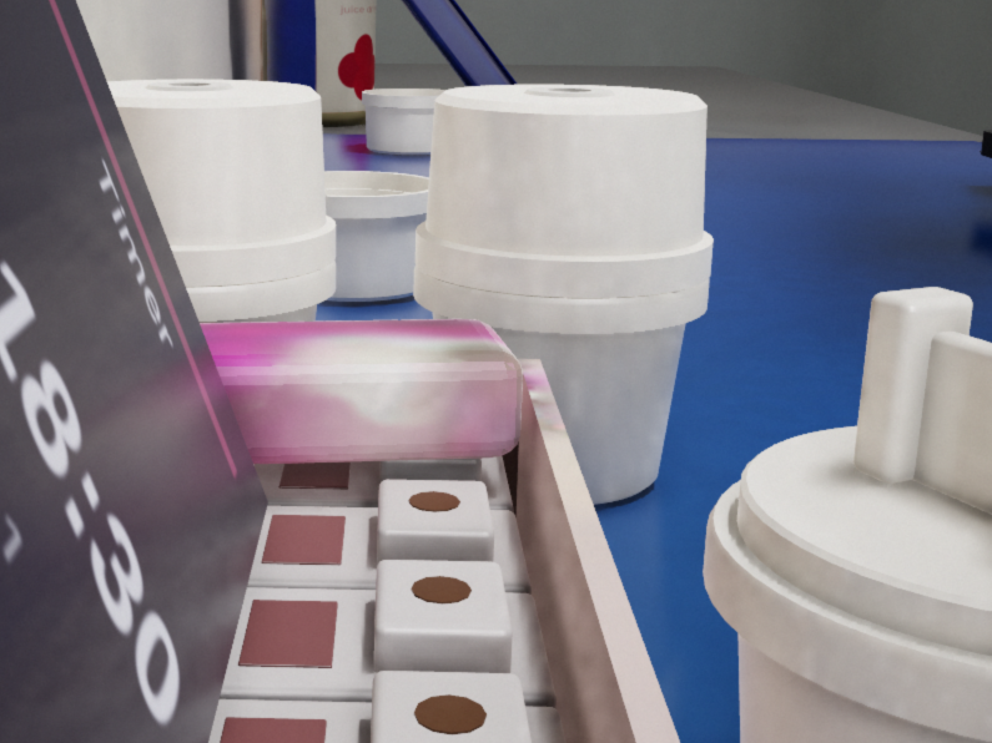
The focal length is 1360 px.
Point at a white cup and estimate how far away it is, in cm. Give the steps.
Location: (517, 168)
Endpoints: (427, 191), (704, 191)
Apparent size = 704 - 427 = 277 px
Physical size ≈ 4.5 cm
Depth = focal length · physical size / apparent size = 1360 · 4.5 / 277 = 22.1 cm
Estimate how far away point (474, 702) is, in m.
0.113
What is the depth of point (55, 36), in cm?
13.2
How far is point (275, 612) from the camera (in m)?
0.140
